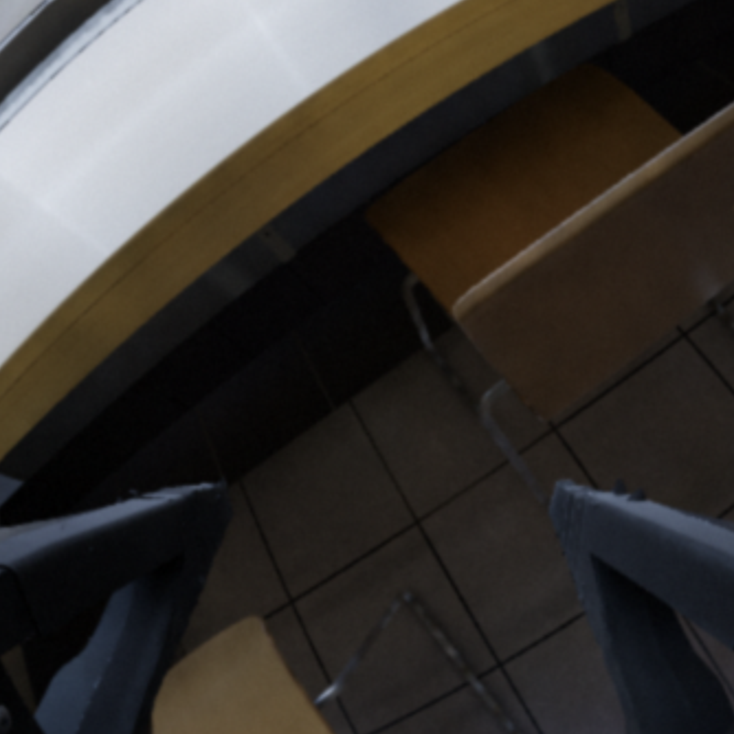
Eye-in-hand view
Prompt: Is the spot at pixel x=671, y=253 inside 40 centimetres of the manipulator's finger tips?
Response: yes

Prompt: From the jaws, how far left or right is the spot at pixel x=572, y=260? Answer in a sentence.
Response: Measured left/right from the fingertips, the spot at pixel x=572, y=260 sits 7.9 centimetres to the right.

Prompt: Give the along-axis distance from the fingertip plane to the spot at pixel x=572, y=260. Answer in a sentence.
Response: In the pointing direction, the distance still to close between the jaws and the spot at pixel x=572, y=260 is 15.7 centimetres.

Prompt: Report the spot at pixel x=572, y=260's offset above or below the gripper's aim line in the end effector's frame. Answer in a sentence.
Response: In the end effector frame, the vertical misalignment between the approach axis and the spot at pixel x=572, y=260 is 2.4 centimetres up.

